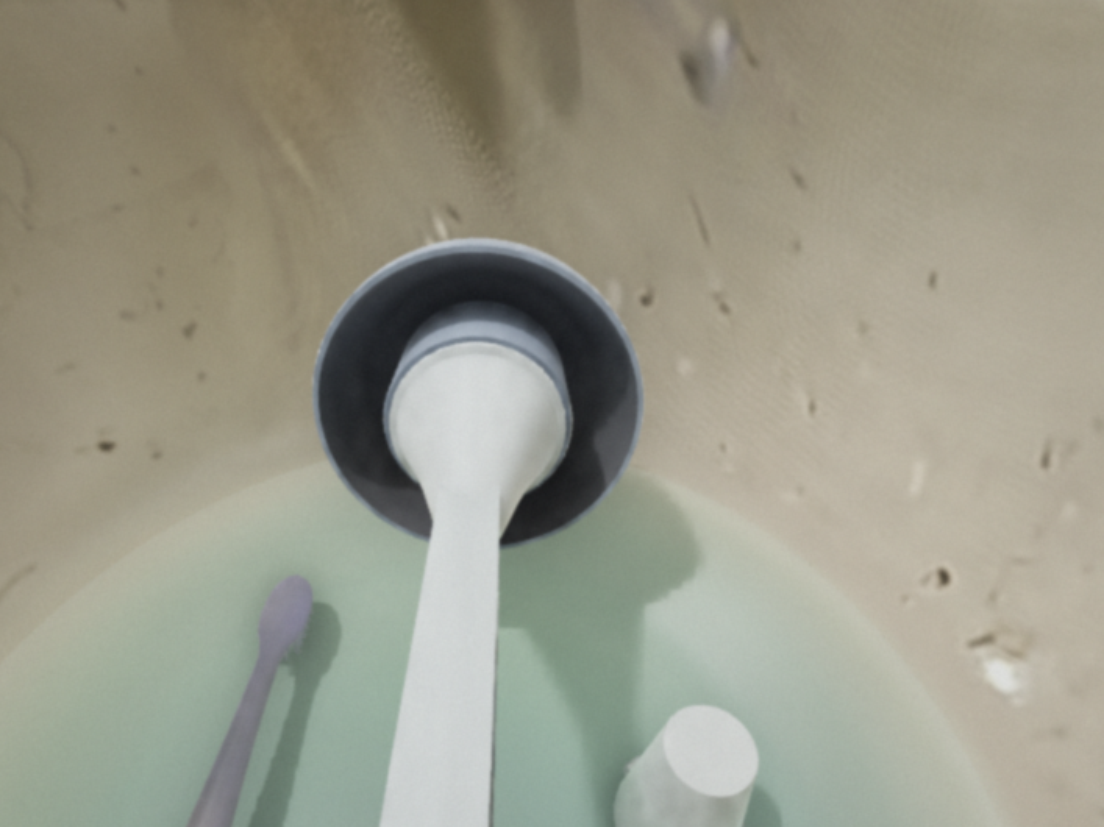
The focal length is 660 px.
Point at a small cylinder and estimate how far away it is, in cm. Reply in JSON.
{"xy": [714, 743], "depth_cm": 16.8}
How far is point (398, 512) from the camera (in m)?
0.216
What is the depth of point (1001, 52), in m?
0.181
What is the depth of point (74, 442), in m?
0.231
